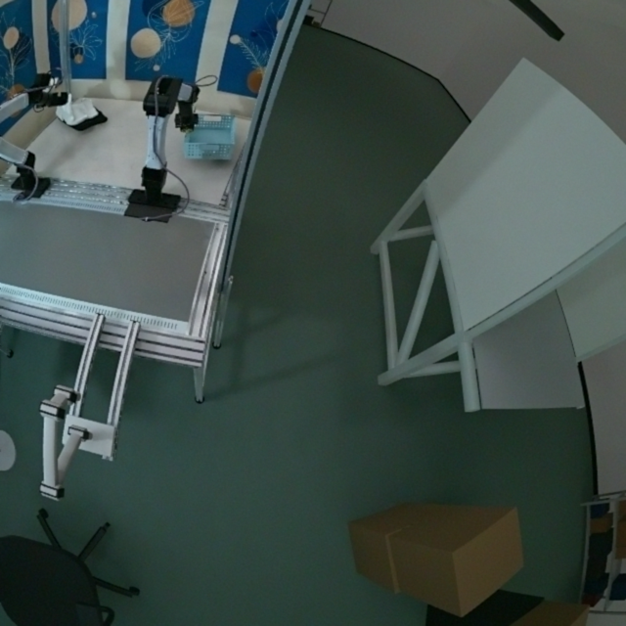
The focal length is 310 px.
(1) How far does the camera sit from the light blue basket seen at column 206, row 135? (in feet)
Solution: approximately 4.0 ft
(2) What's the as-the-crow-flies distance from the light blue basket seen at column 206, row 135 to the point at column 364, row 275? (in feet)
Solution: approximately 4.8 ft
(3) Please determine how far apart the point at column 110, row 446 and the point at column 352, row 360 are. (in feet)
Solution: approximately 4.9 ft
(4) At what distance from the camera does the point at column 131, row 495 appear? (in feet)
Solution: approximately 3.8 ft
